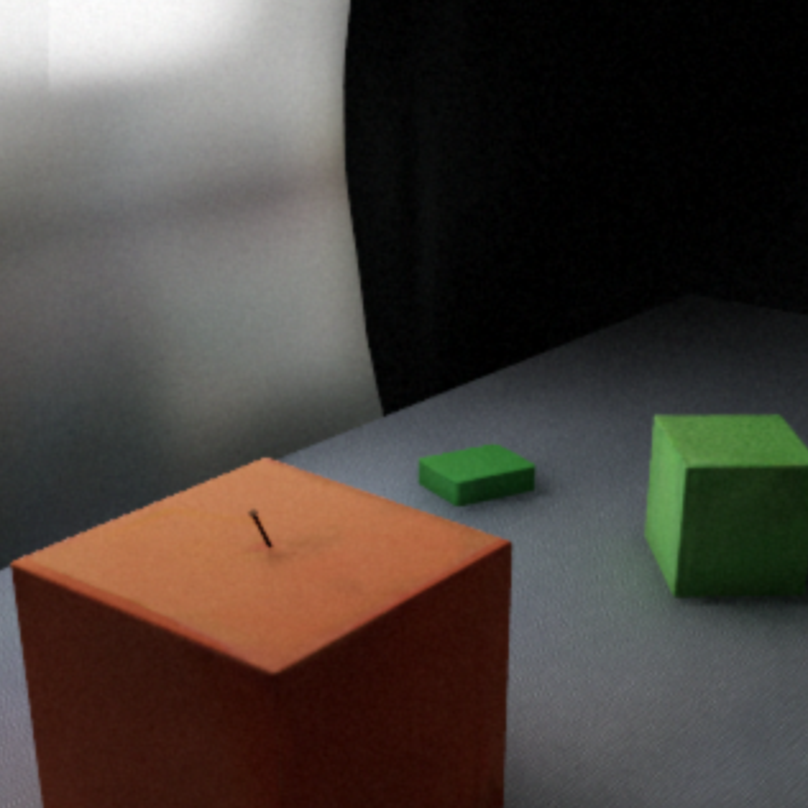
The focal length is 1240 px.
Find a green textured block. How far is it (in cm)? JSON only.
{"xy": [730, 479], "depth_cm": 51.0}
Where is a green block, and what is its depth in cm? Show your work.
Location: (515, 476)
Edge pixels: (420, 485), (533, 464)
Apparent size = √((533 − 420)² + (485 − 464)²) = 115 px
Actual size ≈ 5.9 cm
Depth = focal length × actual size / apparent size = 1240 × 5.9 / 115 = 63.6 cm
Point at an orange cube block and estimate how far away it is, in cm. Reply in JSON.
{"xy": [241, 668], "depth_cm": 30.4}
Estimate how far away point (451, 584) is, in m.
0.344
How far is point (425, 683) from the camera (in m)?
0.347
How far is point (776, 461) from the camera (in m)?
0.512
